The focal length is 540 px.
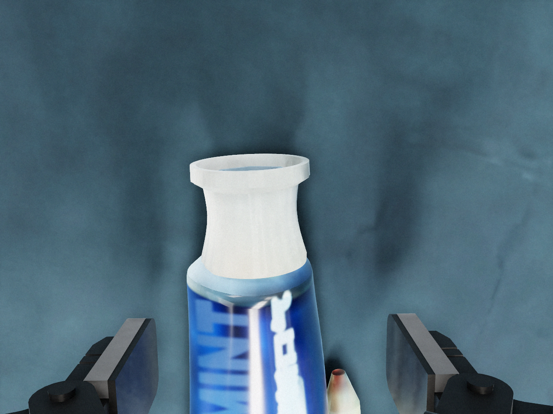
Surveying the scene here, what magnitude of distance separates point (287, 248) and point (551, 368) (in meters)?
0.10

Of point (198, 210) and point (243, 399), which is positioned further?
point (198, 210)

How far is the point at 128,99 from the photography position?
160 mm

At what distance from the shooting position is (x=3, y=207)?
0.17m

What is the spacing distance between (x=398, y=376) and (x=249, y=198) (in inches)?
2.33

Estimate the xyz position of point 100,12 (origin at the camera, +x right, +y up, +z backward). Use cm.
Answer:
(-5.1, 5.6, -15.5)

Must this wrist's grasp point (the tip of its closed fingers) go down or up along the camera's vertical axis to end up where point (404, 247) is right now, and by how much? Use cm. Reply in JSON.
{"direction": "up", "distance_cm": 2.7}

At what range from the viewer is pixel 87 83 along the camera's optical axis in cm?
15.9

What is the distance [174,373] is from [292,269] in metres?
0.06

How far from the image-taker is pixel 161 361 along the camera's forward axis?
6.88 inches

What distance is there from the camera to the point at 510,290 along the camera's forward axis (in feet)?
0.56

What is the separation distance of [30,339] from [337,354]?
0.10 m

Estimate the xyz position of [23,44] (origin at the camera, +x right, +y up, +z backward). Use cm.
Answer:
(-7.4, 4.7, -15.7)

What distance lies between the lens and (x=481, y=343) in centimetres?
17.5

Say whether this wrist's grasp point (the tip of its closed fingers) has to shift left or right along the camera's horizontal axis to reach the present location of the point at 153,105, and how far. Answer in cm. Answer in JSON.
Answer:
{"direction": "left", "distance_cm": 3.5}

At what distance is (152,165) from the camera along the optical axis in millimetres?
163

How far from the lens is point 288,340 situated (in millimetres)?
140

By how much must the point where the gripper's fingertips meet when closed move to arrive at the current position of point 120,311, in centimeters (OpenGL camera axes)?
(-4.8, 0.6, -2.3)

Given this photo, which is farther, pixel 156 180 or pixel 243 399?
pixel 156 180

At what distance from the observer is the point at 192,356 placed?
14.9cm

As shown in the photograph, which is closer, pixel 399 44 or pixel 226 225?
pixel 226 225

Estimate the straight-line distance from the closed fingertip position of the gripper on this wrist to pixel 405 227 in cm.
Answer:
5.6

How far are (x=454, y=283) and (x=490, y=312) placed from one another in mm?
15

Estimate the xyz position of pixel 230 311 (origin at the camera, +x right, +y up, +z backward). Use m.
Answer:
(-0.012, -0.026, -0.136)

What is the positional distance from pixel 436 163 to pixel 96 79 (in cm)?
10.5
